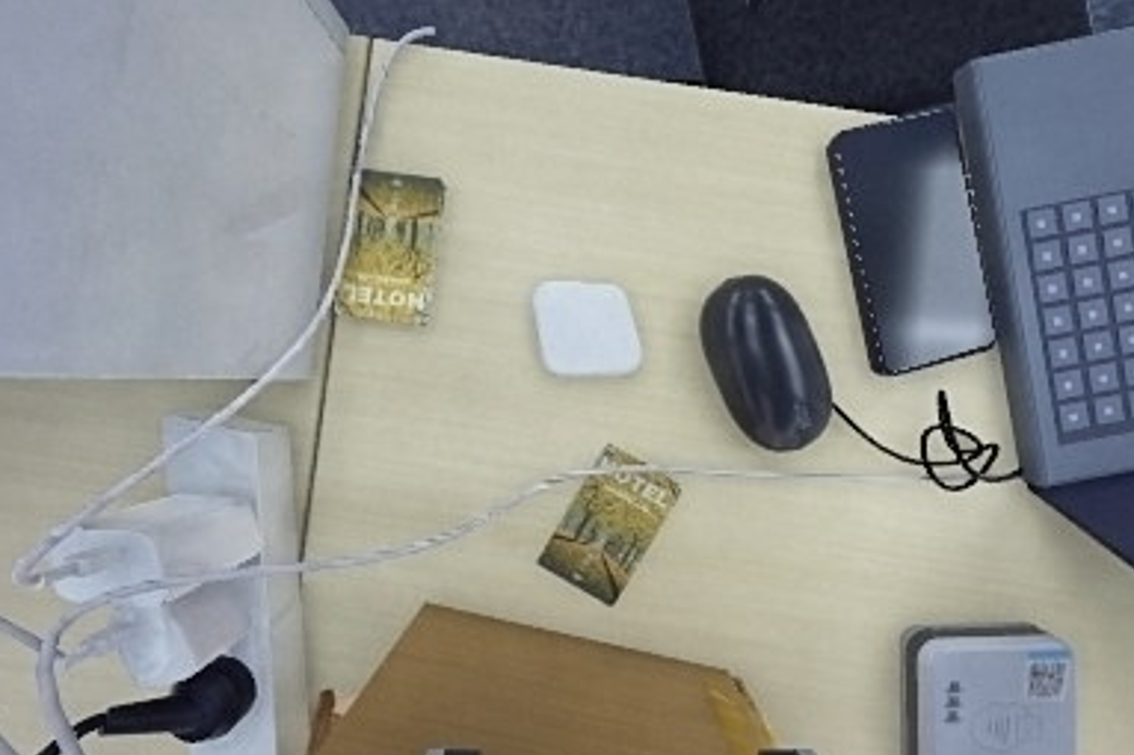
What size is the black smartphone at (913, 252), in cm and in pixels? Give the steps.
True size ~ 14.0 cm
Opposite edges: (888, 122), (936, 363)
Apparent size = sqrt((936 - 888)**2 + (363 - 122)**2) = 246 px
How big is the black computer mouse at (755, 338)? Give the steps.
True size ~ 10.2 cm
Opposite edges: (731, 278), (800, 449)
Apparent size = sqrt((800 - 731)**2 + (449 - 278)**2) = 184 px
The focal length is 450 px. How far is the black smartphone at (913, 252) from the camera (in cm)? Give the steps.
Depth = focal length * true size / apparent size = 450 * 14.0 / 246 = 25.6 cm
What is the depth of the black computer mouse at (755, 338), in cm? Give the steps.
Depth = focal length * true size / apparent size = 450 * 10.2 / 184 = 24.9 cm
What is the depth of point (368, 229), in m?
0.260
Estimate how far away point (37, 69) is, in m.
0.125
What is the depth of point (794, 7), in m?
0.525
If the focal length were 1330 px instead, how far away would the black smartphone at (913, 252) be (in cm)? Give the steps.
Depth = focal length * true size / apparent size = 1330 * 14.0 / 246 = 75.7 cm
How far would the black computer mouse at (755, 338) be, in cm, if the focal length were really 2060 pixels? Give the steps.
Depth = focal length * true size / apparent size = 2060 * 10.2 / 184 = 114.2 cm
